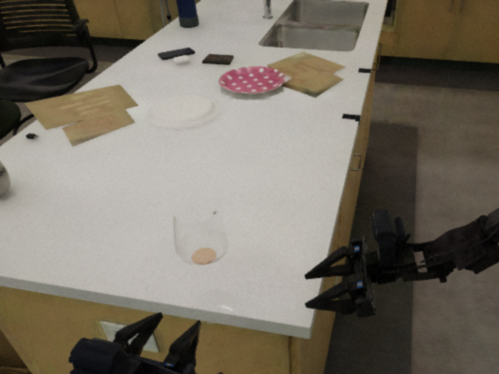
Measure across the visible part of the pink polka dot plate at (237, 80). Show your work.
True span ≈ 22.4 cm
Edge pixels: (219, 80), (285, 80)
Span in pixels = 285 - 219 = 66 px
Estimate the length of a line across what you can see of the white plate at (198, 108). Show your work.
True span ≈ 22.2 cm
Edge pixels: (148, 111), (219, 111)
Span in pixels = 219 - 148 = 71 px
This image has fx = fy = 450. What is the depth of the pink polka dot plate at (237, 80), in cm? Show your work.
Distance = focal length × true span / span in pixels = 450 × 22.4 / 66 = 152.7 cm
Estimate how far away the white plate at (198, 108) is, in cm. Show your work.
Distance = focal length × true span / span in pixels = 450 × 22.2 / 71 = 140.7 cm
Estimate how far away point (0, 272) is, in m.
0.89
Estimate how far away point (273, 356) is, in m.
0.91
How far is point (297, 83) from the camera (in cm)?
155.4
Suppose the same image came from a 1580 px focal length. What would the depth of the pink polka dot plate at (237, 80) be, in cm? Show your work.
Distance = focal length × true span / span in pixels = 1580 × 22.4 / 66 = 536.2 cm
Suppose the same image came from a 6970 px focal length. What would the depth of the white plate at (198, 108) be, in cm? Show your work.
Distance = focal length × true span / span in pixels = 6970 × 22.2 / 71 = 2179.4 cm
